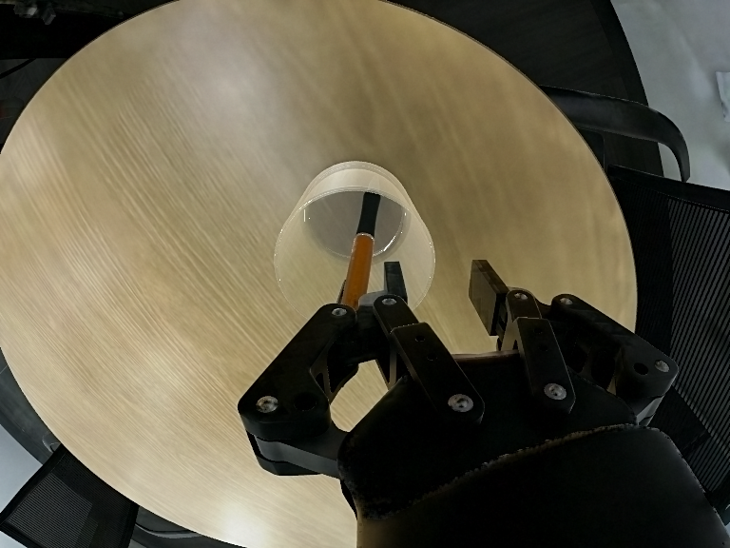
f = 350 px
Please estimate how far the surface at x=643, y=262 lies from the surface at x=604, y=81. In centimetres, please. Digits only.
73.3
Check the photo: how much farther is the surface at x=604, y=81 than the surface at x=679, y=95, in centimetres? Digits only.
21.0
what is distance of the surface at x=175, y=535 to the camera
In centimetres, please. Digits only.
83.6
